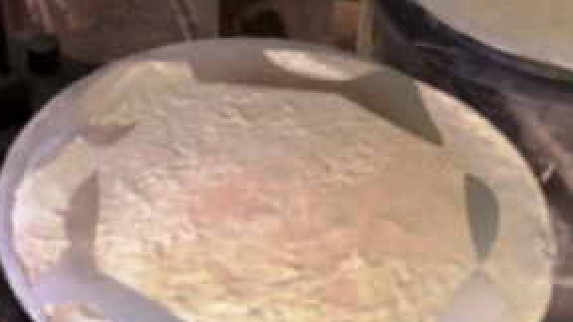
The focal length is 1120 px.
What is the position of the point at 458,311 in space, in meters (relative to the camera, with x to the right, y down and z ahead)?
(0.116, 0.102, 0.778)

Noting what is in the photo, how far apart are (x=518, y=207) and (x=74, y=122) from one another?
13.79 inches

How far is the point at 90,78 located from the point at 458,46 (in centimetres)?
34.9

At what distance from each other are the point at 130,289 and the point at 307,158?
18.5cm

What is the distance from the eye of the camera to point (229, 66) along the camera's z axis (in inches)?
37.70

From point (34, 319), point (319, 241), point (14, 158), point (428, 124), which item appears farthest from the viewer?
point (428, 124)

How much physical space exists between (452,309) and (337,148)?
0.552ft

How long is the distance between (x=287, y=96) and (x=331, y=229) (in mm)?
156

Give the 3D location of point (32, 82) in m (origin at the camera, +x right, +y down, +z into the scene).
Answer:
(-0.399, -0.124, 1.743)

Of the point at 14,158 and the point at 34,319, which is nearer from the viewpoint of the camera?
the point at 34,319

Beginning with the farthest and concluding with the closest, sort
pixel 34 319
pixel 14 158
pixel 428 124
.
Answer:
1. pixel 428 124
2. pixel 14 158
3. pixel 34 319

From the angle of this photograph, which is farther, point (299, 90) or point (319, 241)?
point (299, 90)

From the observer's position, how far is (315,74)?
37.70 inches

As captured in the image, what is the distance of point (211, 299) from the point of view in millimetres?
759

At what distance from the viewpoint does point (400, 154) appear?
0.884 m

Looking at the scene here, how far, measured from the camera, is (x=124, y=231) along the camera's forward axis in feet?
2.620

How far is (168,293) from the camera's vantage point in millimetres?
762

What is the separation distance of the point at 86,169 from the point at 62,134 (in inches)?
1.90

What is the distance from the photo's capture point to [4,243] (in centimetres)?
79.2

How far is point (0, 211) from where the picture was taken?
0.814 metres

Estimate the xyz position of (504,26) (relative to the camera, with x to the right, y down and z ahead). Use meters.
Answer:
(0.194, -0.120, 1.019)

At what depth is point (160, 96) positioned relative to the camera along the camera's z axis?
0.914 meters

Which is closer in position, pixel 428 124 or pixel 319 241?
pixel 319 241
